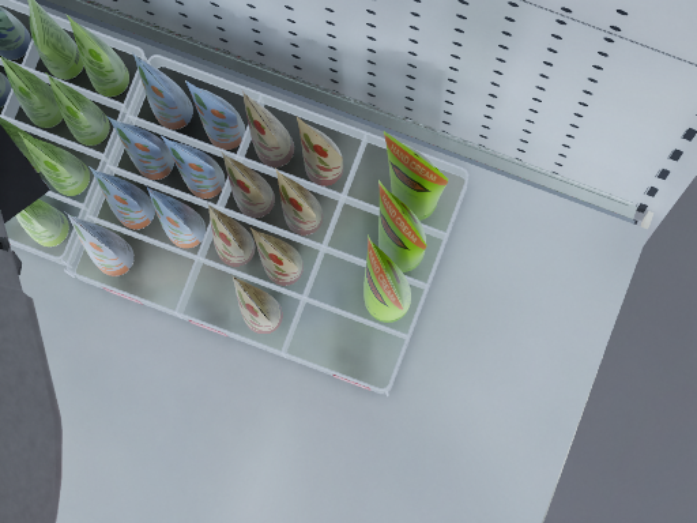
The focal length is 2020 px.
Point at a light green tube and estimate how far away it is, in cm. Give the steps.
Position in the image: (55, 169)
Endpoints: (42, 171), (63, 149)
Size in pixels = √((63 − 42)² + (171 − 149)²) = 30 px
Real size ≈ 1.8 cm
Depth = focal length × real size / size in pixels = 2020 × 1.8 / 30 = 121.2 cm
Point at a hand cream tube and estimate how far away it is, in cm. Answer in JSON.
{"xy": [395, 234], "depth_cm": 115.0}
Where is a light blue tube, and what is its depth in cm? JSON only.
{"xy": [147, 155], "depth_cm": 119.8}
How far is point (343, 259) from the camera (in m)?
1.27
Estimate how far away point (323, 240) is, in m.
1.28
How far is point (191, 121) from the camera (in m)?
1.29
